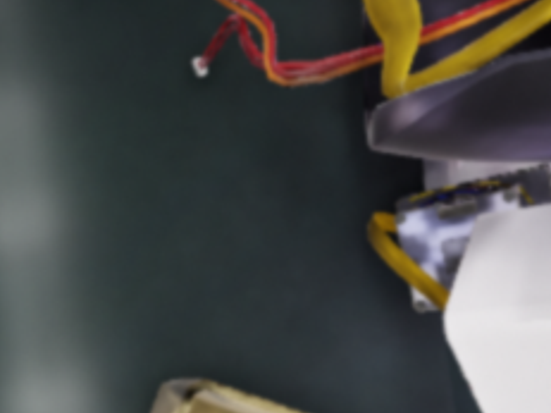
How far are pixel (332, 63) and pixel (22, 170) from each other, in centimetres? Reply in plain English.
Between pixel (332, 63) and pixel (22, 170), the distance is 14.9 centimetres.
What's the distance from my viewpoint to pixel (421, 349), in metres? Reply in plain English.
From the lens, pixel (421, 349) is about 0.283 metres away.
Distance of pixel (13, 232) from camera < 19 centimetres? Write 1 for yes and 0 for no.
0
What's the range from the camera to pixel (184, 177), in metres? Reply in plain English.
In this image, the depth of pixel (184, 177) is roughly 0.270 metres.
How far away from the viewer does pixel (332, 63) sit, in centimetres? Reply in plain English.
The z-distance from the camera to pixel (332, 63) is 17.2 centimetres.
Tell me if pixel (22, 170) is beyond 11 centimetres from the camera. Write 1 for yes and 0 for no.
1
